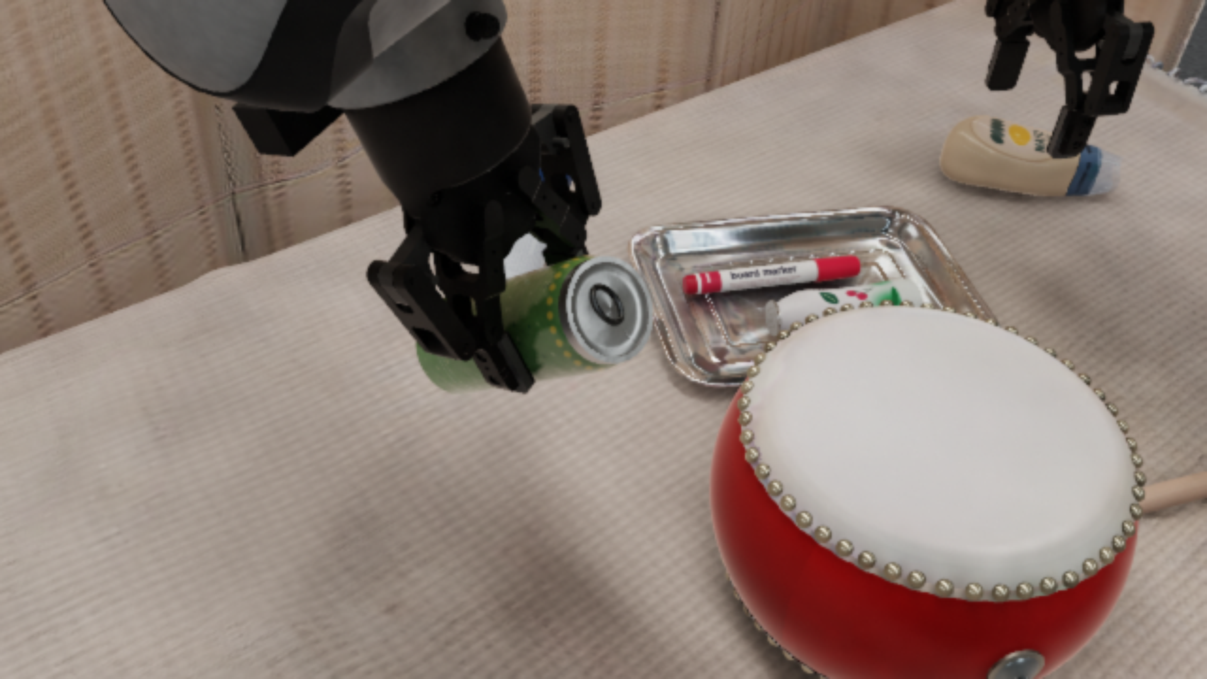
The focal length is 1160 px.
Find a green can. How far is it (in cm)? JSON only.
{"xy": [610, 310], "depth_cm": 54.4}
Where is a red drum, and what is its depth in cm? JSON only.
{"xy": [977, 466], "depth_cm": 61.2}
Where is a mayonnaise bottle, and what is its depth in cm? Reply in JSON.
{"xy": [972, 155], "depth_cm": 101.5}
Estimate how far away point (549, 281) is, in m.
0.542
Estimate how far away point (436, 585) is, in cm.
69.4
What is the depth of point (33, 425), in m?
0.767
